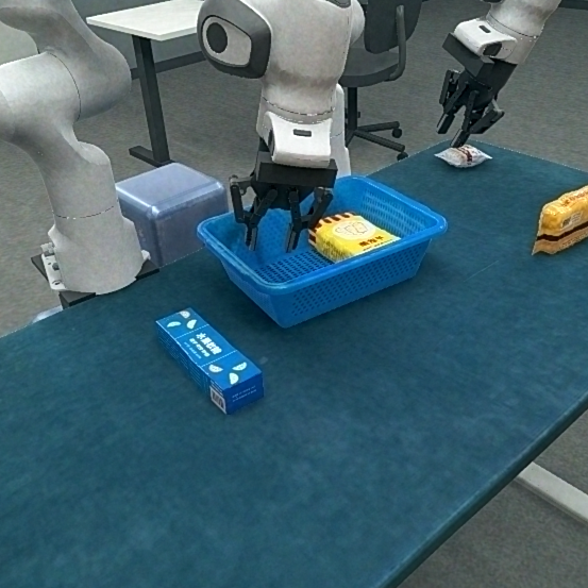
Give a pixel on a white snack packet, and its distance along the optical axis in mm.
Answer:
(471,156), 1488 mm

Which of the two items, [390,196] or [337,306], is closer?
[337,306]

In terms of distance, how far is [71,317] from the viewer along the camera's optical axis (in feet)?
3.58

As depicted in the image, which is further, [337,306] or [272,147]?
[337,306]

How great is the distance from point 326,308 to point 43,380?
1.442 feet

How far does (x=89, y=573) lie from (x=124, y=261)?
1.914 feet

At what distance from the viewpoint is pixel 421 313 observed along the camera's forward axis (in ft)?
3.44

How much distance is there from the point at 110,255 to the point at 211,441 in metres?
0.43

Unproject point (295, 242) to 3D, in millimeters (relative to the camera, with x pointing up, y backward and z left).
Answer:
(70, -908, -1)

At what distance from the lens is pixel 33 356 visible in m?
1.01

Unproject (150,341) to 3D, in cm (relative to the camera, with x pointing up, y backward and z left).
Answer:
(-7.4, -102.4, 22.2)

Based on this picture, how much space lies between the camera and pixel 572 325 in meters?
1.00

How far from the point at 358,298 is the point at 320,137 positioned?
391mm

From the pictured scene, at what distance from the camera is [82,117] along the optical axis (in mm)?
1024

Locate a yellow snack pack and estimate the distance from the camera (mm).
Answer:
(575, 210), 1139 mm

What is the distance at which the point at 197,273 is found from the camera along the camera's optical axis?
46.72 inches

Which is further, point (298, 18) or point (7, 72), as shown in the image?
point (7, 72)

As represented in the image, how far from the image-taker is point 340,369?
945 millimetres

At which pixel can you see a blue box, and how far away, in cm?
(214, 360), 90.5 cm

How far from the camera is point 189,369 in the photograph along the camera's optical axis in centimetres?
93.2
